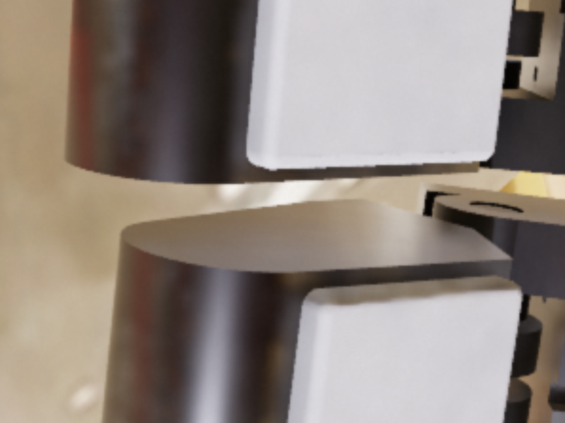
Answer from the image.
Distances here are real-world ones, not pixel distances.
- Measure how far the spot at pixel (406, 262) and the spot at pixel (203, 35) are from each other. Reply in plain English.
- Best guess: 23 millimetres.
- camera to the spot at pixel (201, 321) distance pls
Reply in plain English.
- Its depth is about 72 millimetres.
- Could you estimate how far the spot at pixel (230, 215) is from the camera? Reply in plain English.
- 89 millimetres from the camera.
- Estimate the camera's range to the spot at pixel (266, 391). Reply in plain English.
- 73 millimetres from the camera.
- Tell me how far it is between the spot at pixel (173, 308) and the spot at pixel (201, 321). Reply in plain English.
- I'd say 2 millimetres.
